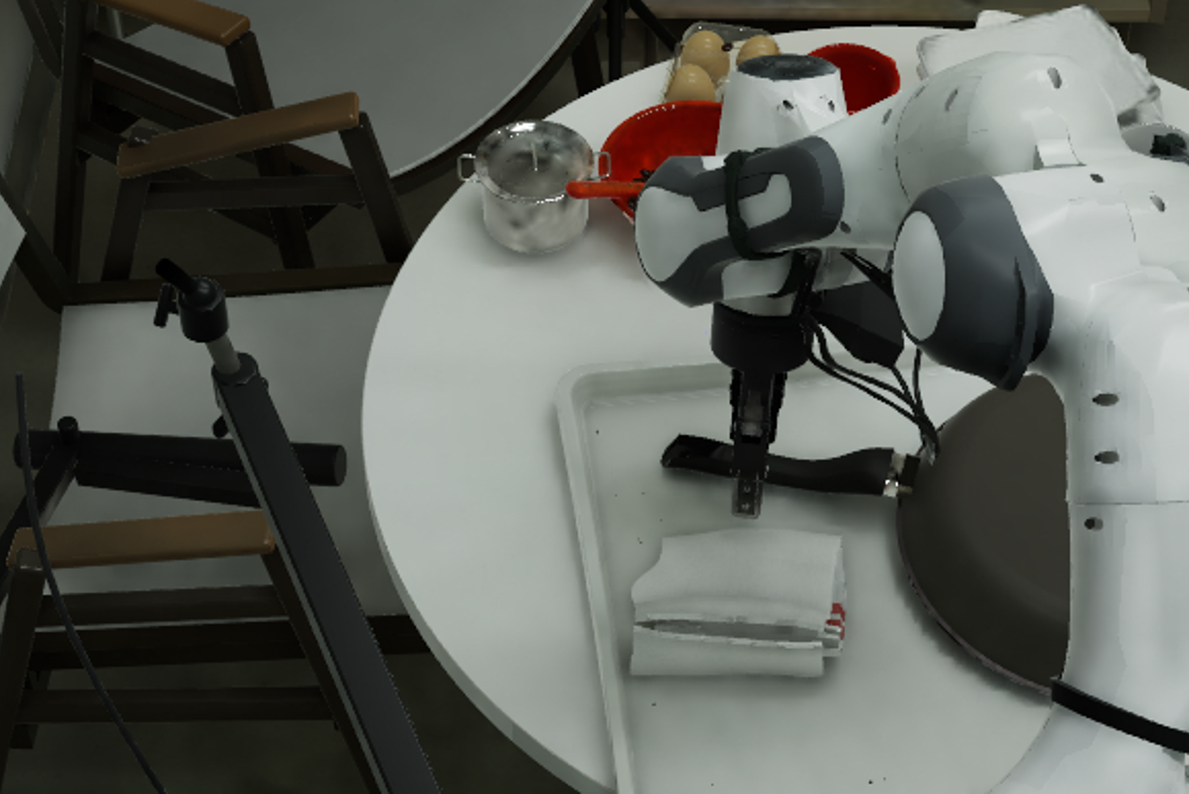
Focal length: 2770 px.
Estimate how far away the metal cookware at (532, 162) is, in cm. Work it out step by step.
Physical size: about 10.0 cm
Endpoints: (474, 162), (593, 162)
Apparent size = 593 - 474 = 119 px
Distance from the camera = focal length * physical size / apparent size = 2770 * 10.0 / 119 = 232.8 cm
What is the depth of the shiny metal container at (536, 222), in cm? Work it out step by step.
Physical size: about 8.5 cm
Endpoints: (484, 216), (584, 228)
Apparent size = sqrt((584 - 484)^2 + (228 - 216)^2) = 101 px
Distance from the camera = focal length * physical size / apparent size = 2770 * 8.5 / 101 = 233.1 cm
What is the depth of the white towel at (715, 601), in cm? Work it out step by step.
Physical size: about 16.1 cm
Endpoints: (631, 600), (846, 603)
Apparent size = sqrt((846 - 631)^2 + (603 - 600)^2) = 215 px
Distance from the camera = focal length * physical size / apparent size = 2770 * 16.1 / 215 = 207.4 cm
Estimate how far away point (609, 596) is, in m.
2.089
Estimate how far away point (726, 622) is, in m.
2.036
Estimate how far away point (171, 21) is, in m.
2.716
